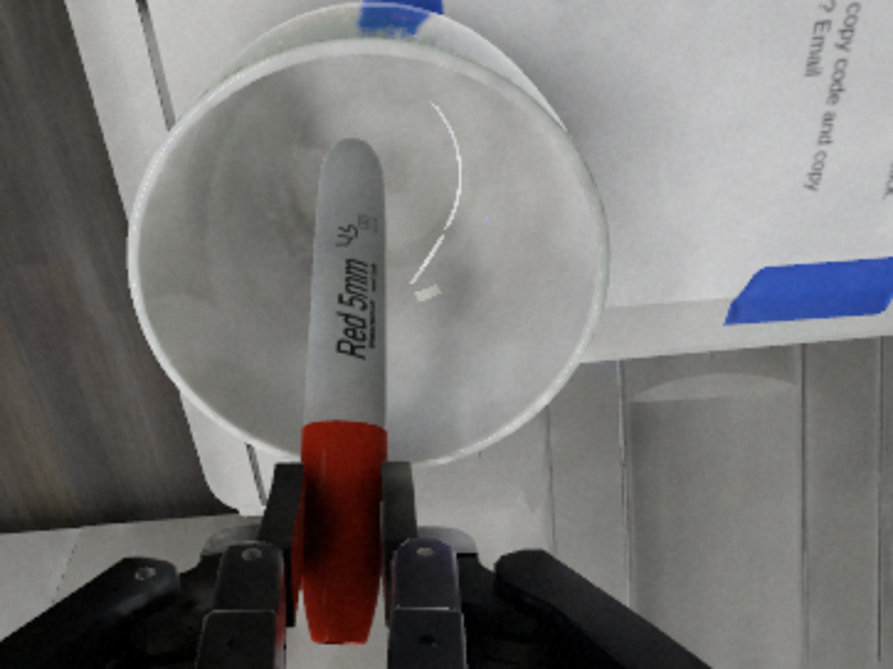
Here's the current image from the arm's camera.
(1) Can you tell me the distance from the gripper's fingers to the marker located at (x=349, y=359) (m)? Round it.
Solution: 0.04 metres
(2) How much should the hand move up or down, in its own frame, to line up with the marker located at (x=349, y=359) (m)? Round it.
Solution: up by 0.03 metres
